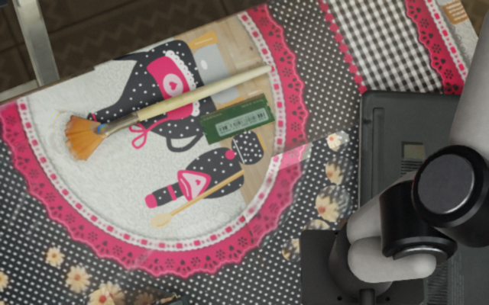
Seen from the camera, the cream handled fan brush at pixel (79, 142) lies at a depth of 4.4 ft.
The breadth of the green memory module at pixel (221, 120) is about 0.1 ft.
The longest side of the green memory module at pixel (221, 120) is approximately 0.2 ft.
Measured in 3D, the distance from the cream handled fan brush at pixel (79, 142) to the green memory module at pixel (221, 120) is 0.5 ft.
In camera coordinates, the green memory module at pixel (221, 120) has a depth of 4.4 ft.
